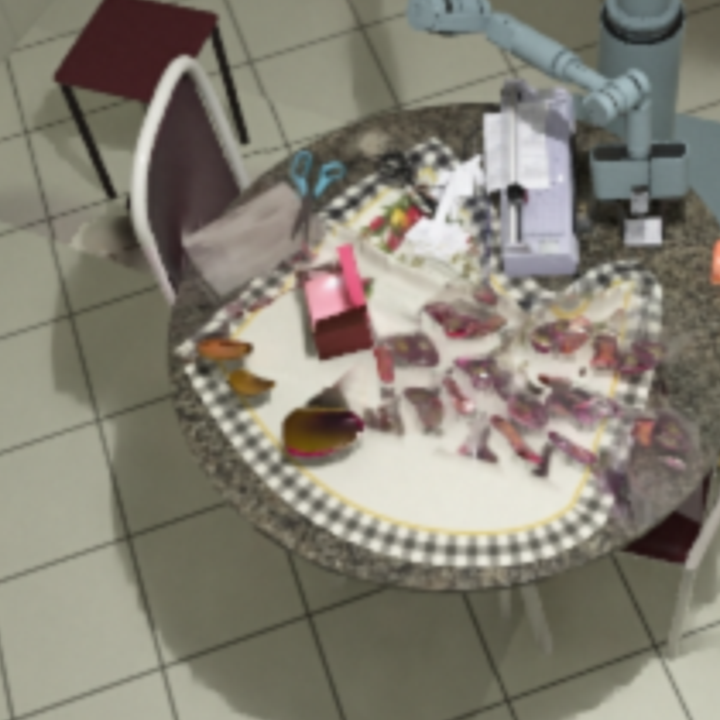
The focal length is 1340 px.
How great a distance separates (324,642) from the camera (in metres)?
2.84

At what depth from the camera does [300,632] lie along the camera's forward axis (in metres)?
2.86

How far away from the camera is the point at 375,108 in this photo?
11.995 ft

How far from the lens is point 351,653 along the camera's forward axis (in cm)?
282.1

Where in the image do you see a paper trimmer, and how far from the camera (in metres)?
(529,224), 2.322 metres

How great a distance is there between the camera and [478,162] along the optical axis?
249.2 cm

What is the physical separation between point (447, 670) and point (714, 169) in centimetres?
124.1

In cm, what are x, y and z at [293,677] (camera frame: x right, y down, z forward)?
(-14.0, 66.7, 280.7)

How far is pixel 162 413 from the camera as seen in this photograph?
320.4 cm

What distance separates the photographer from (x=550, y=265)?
2308 millimetres

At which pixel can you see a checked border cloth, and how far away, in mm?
(440, 498), 2124 mm

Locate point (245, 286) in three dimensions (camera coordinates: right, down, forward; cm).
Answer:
(-20.3, -13.0, 240.0)

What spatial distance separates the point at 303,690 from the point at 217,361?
84.3 centimetres

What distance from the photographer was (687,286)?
7.511ft

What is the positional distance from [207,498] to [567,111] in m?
1.22

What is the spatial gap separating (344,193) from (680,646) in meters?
1.16
